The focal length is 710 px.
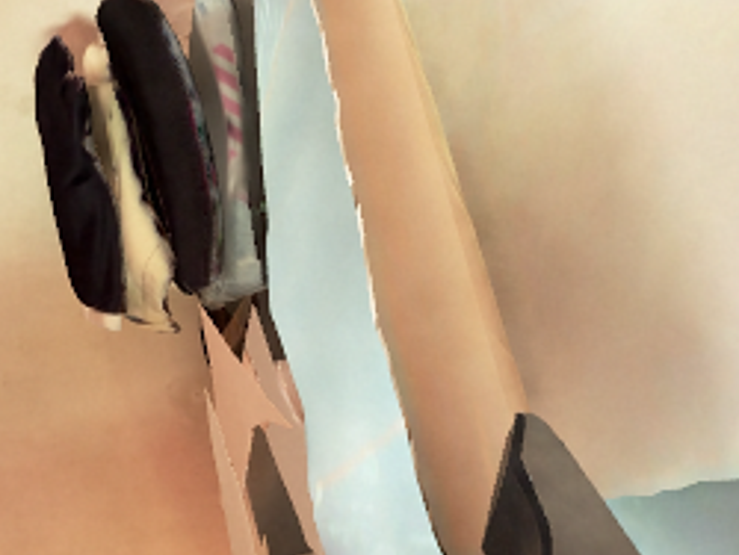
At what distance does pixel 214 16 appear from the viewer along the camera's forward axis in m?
0.565

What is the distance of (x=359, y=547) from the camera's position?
16.21 inches

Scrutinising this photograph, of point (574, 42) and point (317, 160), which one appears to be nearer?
point (574, 42)

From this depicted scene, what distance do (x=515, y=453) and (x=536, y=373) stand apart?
0.507 feet

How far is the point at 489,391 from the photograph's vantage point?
0.189 meters

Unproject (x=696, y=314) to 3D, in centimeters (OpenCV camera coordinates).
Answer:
(8.1, 1.1, 20.4)

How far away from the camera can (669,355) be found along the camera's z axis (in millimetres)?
212

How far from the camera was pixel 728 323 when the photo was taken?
0.643 ft

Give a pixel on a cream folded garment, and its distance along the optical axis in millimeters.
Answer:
(140, 261), 566 millimeters

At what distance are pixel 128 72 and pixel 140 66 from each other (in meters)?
0.021

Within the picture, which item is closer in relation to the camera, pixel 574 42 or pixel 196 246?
pixel 574 42

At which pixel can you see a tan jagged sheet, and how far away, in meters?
[237, 405], 0.582 meters

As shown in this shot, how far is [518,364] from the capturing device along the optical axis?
0.891ft

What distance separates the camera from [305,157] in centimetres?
45.4

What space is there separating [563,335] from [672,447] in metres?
0.050

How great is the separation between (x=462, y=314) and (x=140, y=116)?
45.9cm

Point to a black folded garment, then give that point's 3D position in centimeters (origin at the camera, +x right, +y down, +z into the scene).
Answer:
(190, 231), at (-13.7, -3.4, 52.7)

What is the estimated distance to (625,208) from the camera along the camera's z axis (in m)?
0.223

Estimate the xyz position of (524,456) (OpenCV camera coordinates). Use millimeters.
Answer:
(22, 27, 111)
